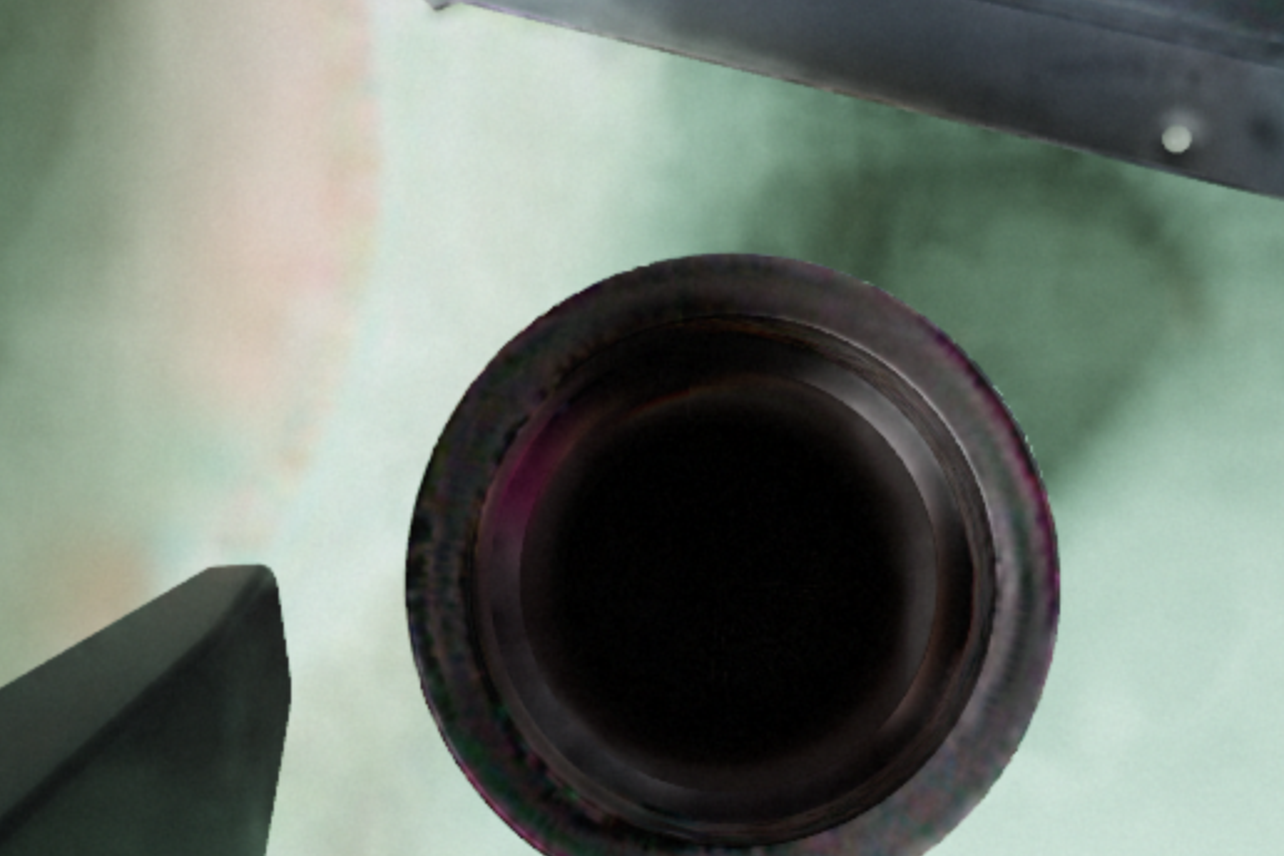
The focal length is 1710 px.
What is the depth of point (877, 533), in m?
0.199
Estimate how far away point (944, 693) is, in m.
0.150
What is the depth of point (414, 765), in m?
0.223
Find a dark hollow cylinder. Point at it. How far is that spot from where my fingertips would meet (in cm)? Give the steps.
Where the fingertips would meet: pixel (807, 611), depth ≈ 11.4 cm
Dark hollow cylinder: pixel (755, 503), depth ≈ 21.3 cm
Forward = object depth - fingertip depth = 21.3 - 11.4 = 9.9 cm
Right of the fingertips ≈ -0.1 cm
Down from the fingertips ≈ 0.3 cm
Straight-line distance = sqrt(forward^2 + right^2 + down^2) = sqrt(9.9^2 + (-0.1)^2 + 0.3^2) = 9.9 cm
